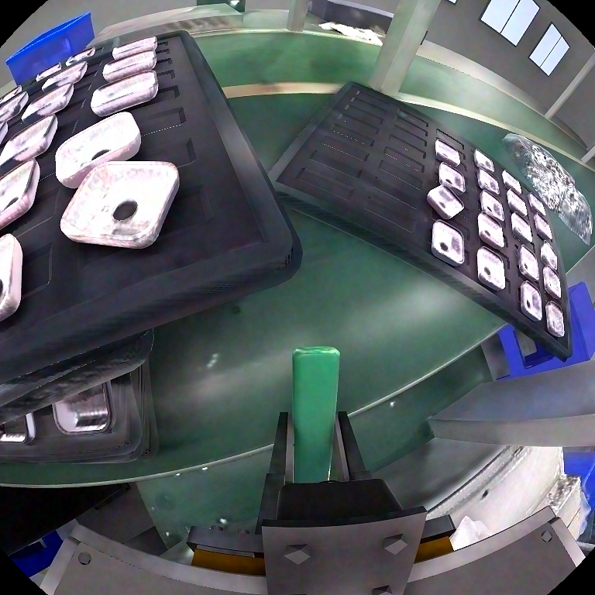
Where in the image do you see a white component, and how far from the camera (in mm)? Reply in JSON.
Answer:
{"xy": [122, 200], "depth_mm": 84}

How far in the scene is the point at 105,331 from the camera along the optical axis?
0.237 ft

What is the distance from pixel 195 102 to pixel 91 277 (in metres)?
0.11

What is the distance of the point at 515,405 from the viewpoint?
0.18m

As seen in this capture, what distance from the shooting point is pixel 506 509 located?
14.0 centimetres

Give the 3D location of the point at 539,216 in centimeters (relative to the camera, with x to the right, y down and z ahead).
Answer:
(39.3, -13.1, 29.4)

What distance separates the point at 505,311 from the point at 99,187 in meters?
0.33

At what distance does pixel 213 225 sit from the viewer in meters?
0.09

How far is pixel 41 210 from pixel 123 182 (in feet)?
0.17

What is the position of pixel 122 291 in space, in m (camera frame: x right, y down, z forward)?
(-0.054, -0.002, 0.070)

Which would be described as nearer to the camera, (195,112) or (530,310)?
(195,112)

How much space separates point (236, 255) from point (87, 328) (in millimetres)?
55

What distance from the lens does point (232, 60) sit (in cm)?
33.7

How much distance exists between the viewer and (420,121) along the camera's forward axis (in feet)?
1.06

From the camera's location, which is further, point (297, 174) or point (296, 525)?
point (297, 174)

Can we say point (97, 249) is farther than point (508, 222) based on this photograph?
No

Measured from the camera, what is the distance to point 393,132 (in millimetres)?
290

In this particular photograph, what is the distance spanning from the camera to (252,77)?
0.31 meters
